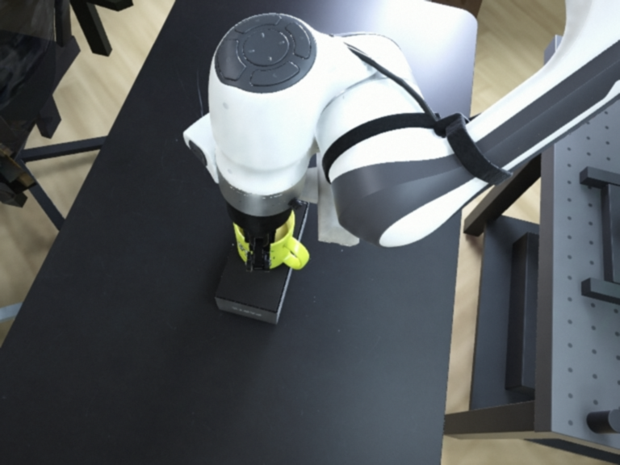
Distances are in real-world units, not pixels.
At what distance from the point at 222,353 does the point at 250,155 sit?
46.1 centimetres

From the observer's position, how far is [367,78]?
35.2 cm

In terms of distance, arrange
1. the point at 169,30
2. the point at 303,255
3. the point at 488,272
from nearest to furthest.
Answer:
the point at 303,255 → the point at 169,30 → the point at 488,272

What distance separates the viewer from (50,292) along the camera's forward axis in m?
0.747

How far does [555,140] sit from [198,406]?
60.0 cm

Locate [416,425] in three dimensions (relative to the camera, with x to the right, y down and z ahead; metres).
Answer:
(0.166, 0.298, 0.711)

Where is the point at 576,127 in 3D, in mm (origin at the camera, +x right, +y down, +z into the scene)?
(189, -74, 324)

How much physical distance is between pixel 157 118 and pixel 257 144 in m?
0.642

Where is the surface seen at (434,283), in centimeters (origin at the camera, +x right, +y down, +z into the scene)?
(22.0, 9.1, 81.1)

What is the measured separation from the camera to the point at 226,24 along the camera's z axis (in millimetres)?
1026

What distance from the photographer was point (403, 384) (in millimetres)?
734

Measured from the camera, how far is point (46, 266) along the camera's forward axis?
0.764 meters

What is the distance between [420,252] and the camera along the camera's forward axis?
834 millimetres

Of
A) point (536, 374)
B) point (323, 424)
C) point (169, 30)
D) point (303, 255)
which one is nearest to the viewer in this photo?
point (303, 255)

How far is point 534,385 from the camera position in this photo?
124.5cm

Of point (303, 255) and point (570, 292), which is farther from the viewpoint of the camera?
point (570, 292)

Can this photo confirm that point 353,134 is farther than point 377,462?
No

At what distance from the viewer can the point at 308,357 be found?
29.10 inches

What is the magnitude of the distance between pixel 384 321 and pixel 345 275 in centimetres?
10.2

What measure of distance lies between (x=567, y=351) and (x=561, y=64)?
599 mm

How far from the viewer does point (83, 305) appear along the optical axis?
0.743 m

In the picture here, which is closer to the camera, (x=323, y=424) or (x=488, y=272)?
(x=323, y=424)
